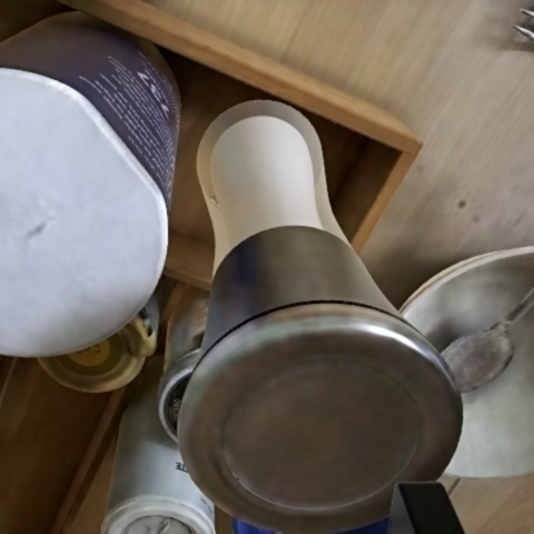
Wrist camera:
Q1. Which way must you shift to be aligned with the white grinder at <249, 150>: left or right?
1. left
2. right
A1. 2.

Q2. In the image seen by the wrist camera, must the arm shift upward or downward to aim at the white grinder at <249, 150>?
1. down
2. up
A2. 2.

Q3. whats the distance to pixel <467, 91> from the gripper fingers
1. 26 cm
2. 43 cm
A3. 1.

Q4. remaining TCP advance to the white grinder at <249, 150>?
1. 33 cm
2. 16 cm
3. 8 cm
A4. 2.

